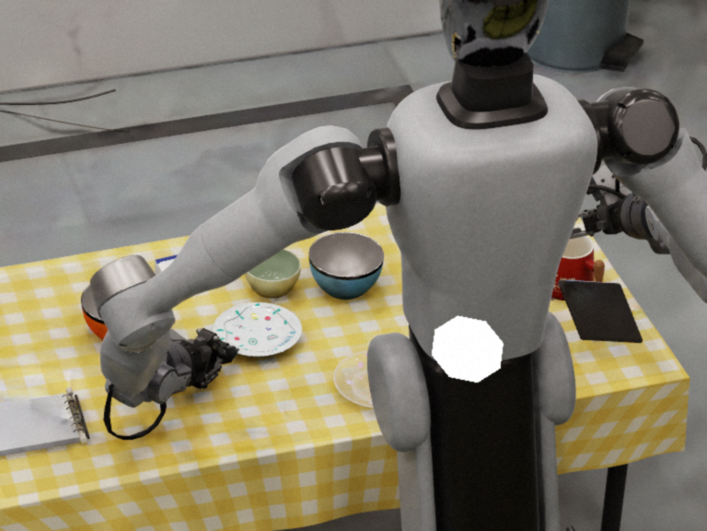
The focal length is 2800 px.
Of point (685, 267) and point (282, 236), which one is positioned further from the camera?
point (685, 267)

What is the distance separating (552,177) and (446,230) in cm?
15.4

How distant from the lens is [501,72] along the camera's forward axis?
360.9 cm

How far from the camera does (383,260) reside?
14.905 feet

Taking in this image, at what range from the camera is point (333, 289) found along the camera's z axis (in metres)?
4.523

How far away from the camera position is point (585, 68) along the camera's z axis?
5816mm

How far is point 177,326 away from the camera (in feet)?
14.727

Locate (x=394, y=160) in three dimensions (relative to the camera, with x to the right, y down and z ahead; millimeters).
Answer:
(53, -136, 3641)

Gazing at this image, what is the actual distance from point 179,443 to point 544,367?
65.1 cm

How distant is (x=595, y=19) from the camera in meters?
5.750

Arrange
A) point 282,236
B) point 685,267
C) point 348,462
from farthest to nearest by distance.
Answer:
point 348,462
point 685,267
point 282,236

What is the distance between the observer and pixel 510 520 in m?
3.929

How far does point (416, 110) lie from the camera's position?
3654 millimetres

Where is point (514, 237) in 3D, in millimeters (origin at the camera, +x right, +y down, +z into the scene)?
(211, -37, 3673)

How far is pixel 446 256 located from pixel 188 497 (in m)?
0.762

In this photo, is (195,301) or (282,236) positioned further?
(195,301)

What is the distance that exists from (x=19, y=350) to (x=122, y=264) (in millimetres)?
683

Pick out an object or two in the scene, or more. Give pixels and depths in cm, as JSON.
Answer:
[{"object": "white ring binder", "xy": [18, 430], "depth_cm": 425.3}, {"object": "thin black slab", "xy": [599, 311], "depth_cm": 442.1}, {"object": "white painted plate", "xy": [255, 320], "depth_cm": 449.1}, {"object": "blue steel bowl", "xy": [337, 270], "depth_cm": 460.2}]
